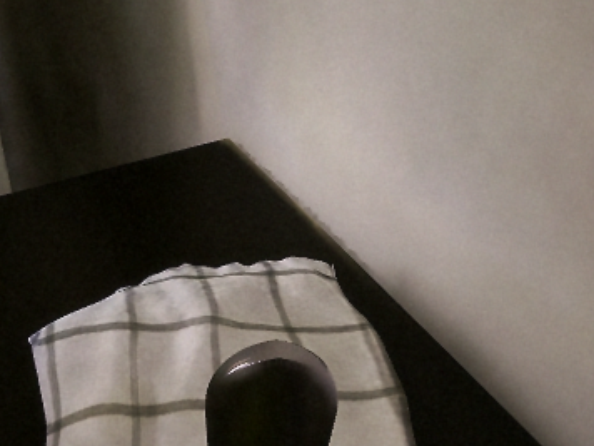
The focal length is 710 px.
Question: Say the depth of the spot at (371, 299). I need it in mm.
Answer: 382 mm

Question: the depth at the spot at (9, 344) (mm)?
Answer: 331 mm

Question: What's the depth to the spot at (234, 390) (mm)?
Answer: 73 mm

Question: The spot at (24, 223) is how far from the camera (mm)?
Answer: 409 mm

Question: What is the depth value of the spot at (152, 436) (mm)?
Answer: 269 mm

